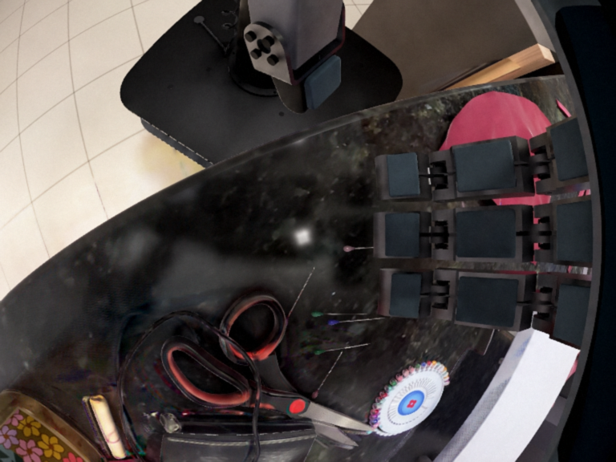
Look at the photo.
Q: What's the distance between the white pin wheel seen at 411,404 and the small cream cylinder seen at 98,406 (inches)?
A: Approximately 9.8 inches.
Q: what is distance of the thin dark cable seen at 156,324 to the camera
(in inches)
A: The thin dark cable seen at 156,324 sits about 5.3 inches away.
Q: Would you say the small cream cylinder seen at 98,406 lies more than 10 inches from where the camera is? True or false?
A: false
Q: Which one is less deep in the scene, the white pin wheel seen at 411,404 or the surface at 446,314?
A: The surface at 446,314 is closer.
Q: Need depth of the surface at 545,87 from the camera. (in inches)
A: Estimated at 10.1 inches.
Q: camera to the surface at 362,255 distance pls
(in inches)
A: Around 6.8 inches.
